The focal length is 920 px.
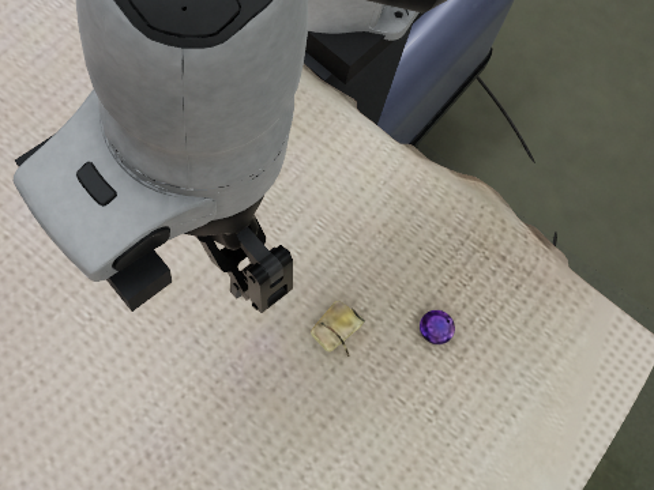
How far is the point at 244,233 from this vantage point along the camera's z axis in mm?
520

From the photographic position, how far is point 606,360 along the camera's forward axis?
28.54 inches

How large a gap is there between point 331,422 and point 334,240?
0.483 feet

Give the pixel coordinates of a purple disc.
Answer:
[433,324]

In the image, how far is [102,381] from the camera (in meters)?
0.67

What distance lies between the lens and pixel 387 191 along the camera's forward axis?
760 millimetres

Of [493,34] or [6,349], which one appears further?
[493,34]

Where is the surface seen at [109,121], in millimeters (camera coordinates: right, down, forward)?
(-94, -53, 400)

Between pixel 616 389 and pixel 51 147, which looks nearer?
pixel 51 147

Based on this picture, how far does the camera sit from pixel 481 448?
2.239ft

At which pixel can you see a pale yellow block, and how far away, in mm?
[326, 327], 696 mm

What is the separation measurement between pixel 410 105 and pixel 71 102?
599mm

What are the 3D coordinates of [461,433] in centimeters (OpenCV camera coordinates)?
(10.0, 14.1, 68.5)

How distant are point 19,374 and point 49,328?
39 mm

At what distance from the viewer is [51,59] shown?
2.517 ft

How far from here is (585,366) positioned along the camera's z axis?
72.0 cm

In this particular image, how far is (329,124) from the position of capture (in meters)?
0.78

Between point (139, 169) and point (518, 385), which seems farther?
point (518, 385)

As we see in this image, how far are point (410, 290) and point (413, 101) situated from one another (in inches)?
22.82
